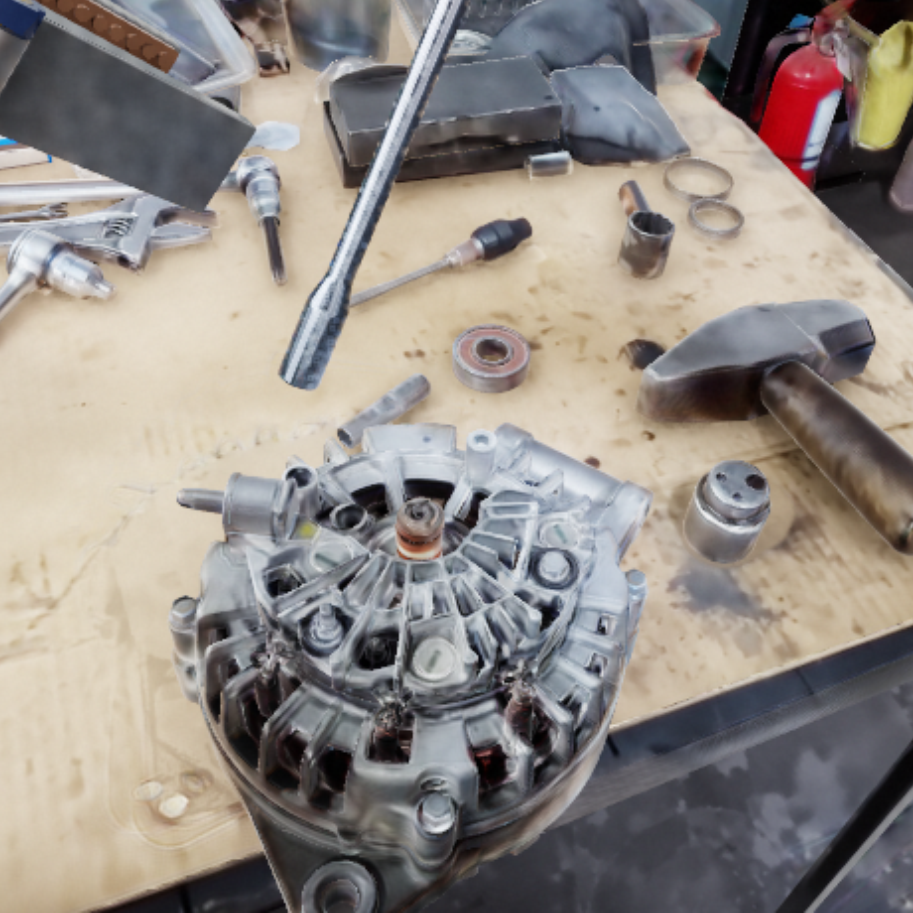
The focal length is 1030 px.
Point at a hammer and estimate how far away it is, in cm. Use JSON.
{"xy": [767, 342], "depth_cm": 51.1}
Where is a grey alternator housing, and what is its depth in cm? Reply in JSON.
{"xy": [495, 602], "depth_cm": 25.5}
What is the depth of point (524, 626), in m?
0.261
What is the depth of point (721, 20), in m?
1.495
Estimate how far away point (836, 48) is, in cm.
159.0
